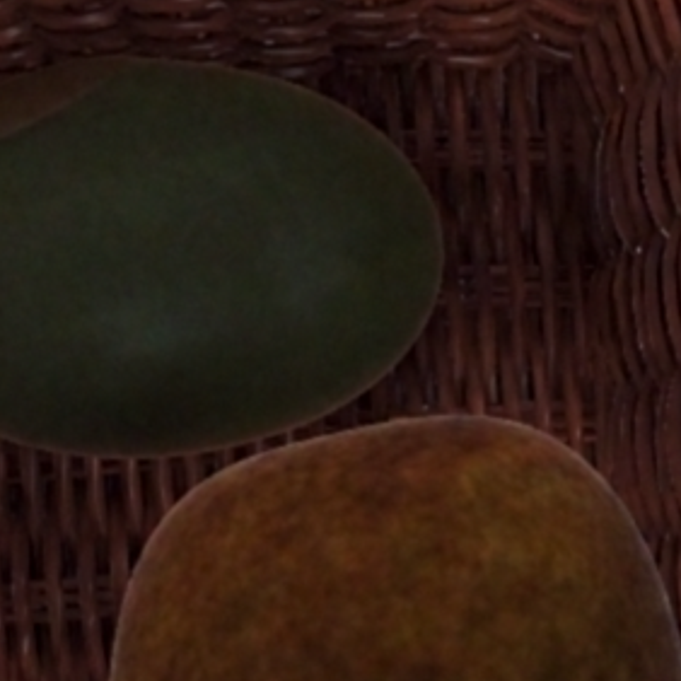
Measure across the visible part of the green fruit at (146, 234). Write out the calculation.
Actual size ≈ 5.4 cm
Endpoints: (146, 58), (146, 458)
Size in the image = 458 - 58 = 400 px
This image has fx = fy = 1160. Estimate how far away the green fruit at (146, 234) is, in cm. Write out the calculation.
Depth = focal length · actual size / size in the image = 1160 · 5.4 / 400 = 15.7 cm
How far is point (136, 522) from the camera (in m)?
0.193
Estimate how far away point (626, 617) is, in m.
0.099
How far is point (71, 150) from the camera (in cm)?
14.7
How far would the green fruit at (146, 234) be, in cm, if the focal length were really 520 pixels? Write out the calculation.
Depth = focal length · actual size / size in the image = 520 · 5.4 / 400 = 7.0 cm
